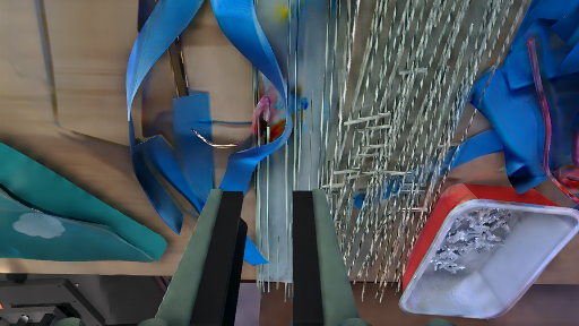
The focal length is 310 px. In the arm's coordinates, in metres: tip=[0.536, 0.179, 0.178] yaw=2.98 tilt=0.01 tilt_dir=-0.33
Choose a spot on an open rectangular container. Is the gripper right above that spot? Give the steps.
Open rectangular container: at (490, 257)
Spot straight below the gripper: (279, 91)
Offset right in the image: about 0.232 m
Offset up in the image: about -0.206 m
Image right, in the arm's axes = (cos(yaw), sin(yaw)) = (cos(2.98), sin(2.98)) = (-0.987, 0.161)
Image up, in the arm's axes = (-sin(yaw), cos(yaw)) = (-0.161, -0.987)
Move = offset right * image right + offset up * image up = 0.232 * (-0.987, 0.161) + (-0.206) * (-0.161, -0.987) = (-0.196, 0.241) m
New position = tip + move = (0.536, 0.179) + (-0.196, 0.241) = (0.340, 0.420) m
Distance to move = sqrt((-0.196)^2 + 0.241^2) = 0.311 m
Lined up (within 0.02 m)? 0.311 >= 0.02, so no
